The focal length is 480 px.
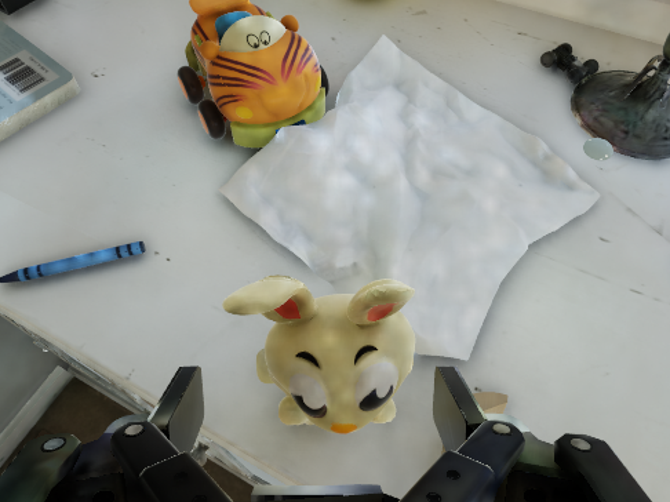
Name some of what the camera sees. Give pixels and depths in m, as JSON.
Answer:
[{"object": "cream bunny toy", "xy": [305, 355], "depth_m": 0.168}, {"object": "orange toy car", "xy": [241, 43], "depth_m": 0.305}, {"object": "dark metal holder", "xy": [637, 113], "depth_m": 0.344}, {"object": "white crumpled sheet", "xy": [342, 179], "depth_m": 0.309}]

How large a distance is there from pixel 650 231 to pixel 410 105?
0.184 m

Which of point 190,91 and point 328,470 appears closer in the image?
point 328,470

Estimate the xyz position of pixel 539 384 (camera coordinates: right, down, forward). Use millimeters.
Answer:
(109, 71, 260)

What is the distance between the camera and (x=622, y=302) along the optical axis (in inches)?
11.26

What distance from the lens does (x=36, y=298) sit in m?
0.280

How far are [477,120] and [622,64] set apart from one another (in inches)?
5.91

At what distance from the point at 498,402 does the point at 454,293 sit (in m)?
0.063

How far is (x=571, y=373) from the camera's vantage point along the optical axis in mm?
264

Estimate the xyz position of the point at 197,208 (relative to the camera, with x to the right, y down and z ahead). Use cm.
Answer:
(-9.2, -2.8, 31.5)

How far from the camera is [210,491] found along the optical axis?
102 mm

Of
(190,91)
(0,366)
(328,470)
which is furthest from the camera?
(0,366)

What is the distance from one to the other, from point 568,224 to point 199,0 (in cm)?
29.8

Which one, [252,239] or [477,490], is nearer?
[477,490]

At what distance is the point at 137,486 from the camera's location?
0.366ft

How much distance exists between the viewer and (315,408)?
0.171m

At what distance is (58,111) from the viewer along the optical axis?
1.184 ft

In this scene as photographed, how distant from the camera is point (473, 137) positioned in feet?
1.139
